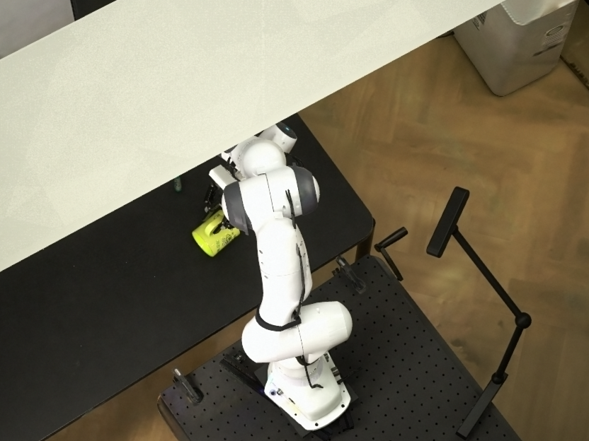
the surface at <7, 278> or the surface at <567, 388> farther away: the surface at <567, 388>
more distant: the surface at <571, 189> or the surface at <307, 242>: the surface at <571, 189>
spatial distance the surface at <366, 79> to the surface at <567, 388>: 4 feet
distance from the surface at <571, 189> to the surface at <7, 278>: 6 feet
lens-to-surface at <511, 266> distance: 17 feet
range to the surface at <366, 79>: 18 feet
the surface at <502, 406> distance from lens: 17 feet
